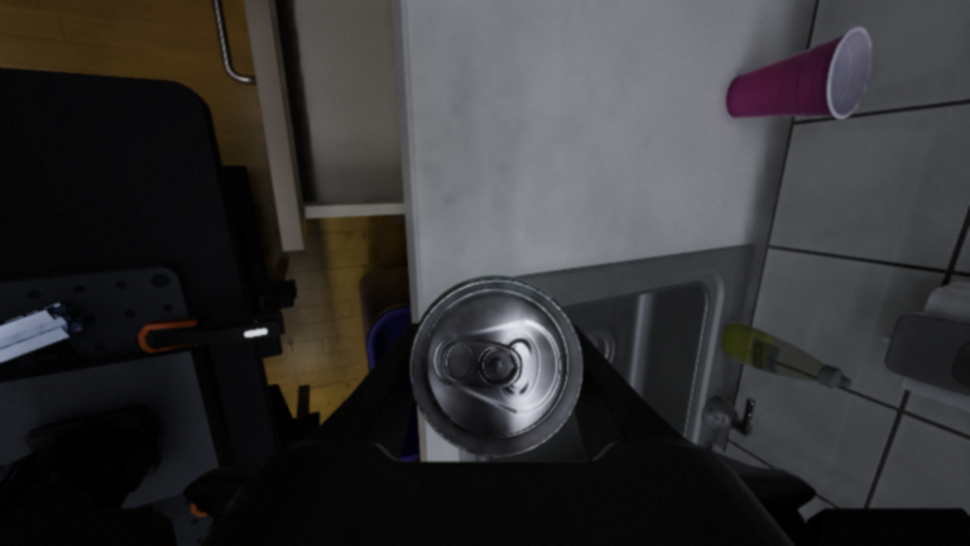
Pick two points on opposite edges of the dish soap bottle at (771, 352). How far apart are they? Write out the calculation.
Actual span ≈ 6.1 cm
Edge pixels: (764, 371), (777, 337)
Span in pixels = √((777 - 764)² + (371 - 337)²) = 36 px
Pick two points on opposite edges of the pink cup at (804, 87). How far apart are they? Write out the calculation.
Actual span ≈ 7.8 cm
Edge pixels: (791, 55), (816, 116)
Span in pixels = √((816 - 791)² + (116 - 55)²) = 66 px
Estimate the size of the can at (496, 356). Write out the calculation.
Actual span ≈ 5.5 cm
Edge pixels: (496, 275), (496, 457)
Span in pixels = 457 - 275 = 182 px
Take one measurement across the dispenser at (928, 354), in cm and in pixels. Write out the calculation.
Actual span ≈ 7.9 cm
Edge pixels: (923, 382), (936, 316)
Span in pixels = √((936 - 923)² + (382 - 316)²) = 67 px
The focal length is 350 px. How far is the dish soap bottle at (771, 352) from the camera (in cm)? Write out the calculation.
Depth = focal length × actual span / span in pixels = 350 × 6.1 / 36 = 59.3 cm
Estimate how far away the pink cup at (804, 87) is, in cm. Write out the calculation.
Depth = focal length × actual span / span in pixels = 350 × 7.8 / 66 = 41.4 cm
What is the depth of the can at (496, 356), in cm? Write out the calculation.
Depth = focal length × actual span / span in pixels = 350 × 5.5 / 182 = 10.6 cm
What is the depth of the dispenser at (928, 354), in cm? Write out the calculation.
Depth = focal length × actual span / span in pixels = 350 × 7.9 / 67 = 41.3 cm
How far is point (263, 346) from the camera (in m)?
1.004
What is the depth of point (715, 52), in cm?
45.3
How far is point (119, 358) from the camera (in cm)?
29.0
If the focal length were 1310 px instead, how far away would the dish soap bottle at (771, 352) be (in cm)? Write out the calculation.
Depth = focal length × actual span / span in pixels = 1310 × 6.1 / 36 = 222.0 cm
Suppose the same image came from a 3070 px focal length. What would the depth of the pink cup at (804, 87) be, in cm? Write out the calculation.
Depth = focal length × actual span / span in pixels = 3070 × 7.8 / 66 = 362.8 cm
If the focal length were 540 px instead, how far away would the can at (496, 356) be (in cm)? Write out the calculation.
Depth = focal length × actual span / span in pixels = 540 × 5.5 / 182 = 16.3 cm
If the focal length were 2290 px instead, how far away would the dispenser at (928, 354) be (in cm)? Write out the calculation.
Depth = focal length × actual span / span in pixels = 2290 × 7.9 / 67 = 270.0 cm
